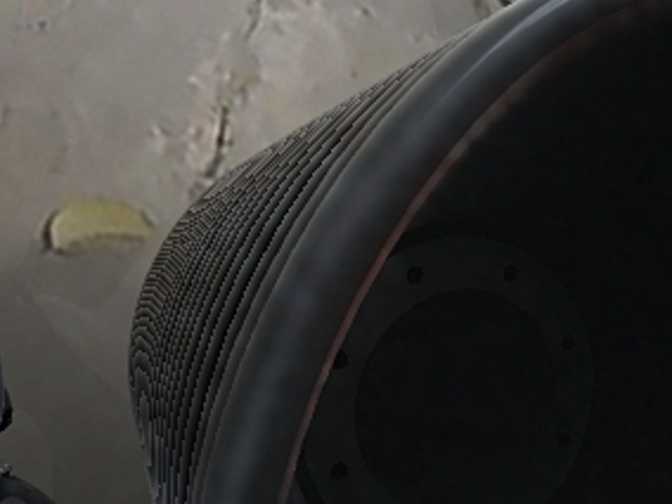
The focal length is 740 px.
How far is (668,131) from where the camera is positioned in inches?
9.40

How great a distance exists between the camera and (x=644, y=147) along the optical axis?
0.831ft

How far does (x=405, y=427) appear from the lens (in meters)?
0.319

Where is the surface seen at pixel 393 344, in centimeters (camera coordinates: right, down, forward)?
(2.5, 4.0, 31.9)

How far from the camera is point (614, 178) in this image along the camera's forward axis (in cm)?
28.0

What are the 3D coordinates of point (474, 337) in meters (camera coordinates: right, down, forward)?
(0.063, 0.038, 0.329)

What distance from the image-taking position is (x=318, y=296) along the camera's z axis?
11.5 centimetres

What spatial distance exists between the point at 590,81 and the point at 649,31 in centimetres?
3.1

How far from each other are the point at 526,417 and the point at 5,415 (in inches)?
13.94

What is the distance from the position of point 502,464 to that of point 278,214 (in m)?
0.224

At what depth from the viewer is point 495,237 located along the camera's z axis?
33.9 cm

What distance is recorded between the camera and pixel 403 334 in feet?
1.049

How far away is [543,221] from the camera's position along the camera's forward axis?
0.327 meters

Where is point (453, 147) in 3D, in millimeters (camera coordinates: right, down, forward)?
(20, -18, 125)

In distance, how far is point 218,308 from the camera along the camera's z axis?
0.173 m
